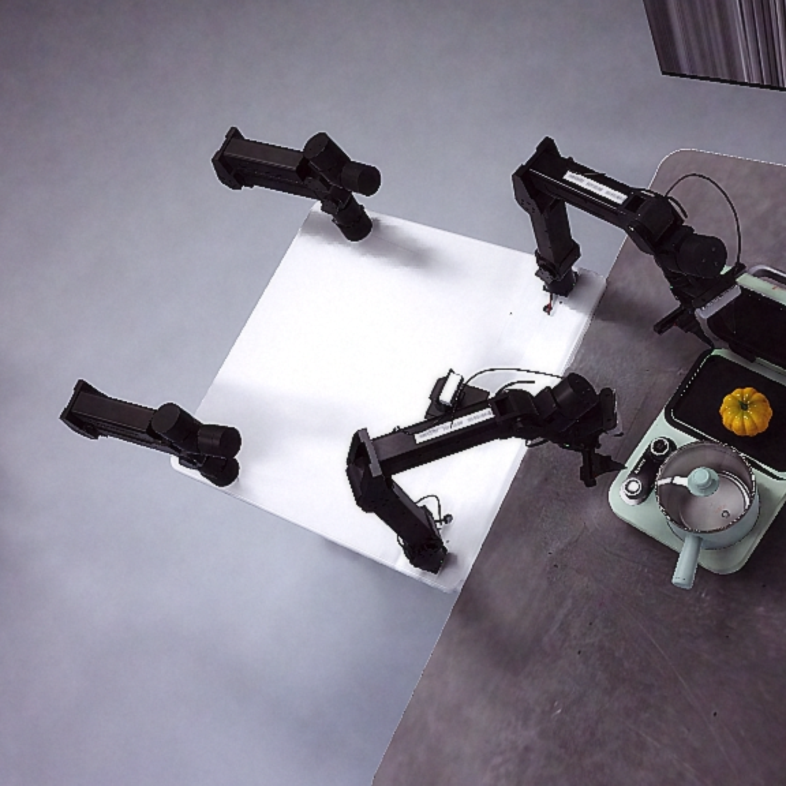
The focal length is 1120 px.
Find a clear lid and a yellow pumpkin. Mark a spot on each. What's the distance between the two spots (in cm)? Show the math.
Clear lid: pixel (697, 470), depth ≈ 176.5 cm
Yellow pumpkin: pixel (749, 408), depth ≈ 187.3 cm
Difference across the image ≈ 14.8 cm
Depth difference = 187.3 − 176.5 = 10.8 cm
Total distance = √(difference across the image² + depth difference²) = √(14.8² + 10.8²) = 18.3 cm
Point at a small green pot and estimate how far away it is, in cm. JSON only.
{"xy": [728, 538], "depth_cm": 179.9}
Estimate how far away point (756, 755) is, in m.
1.731
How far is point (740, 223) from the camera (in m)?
2.149
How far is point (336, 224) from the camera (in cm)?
240.7
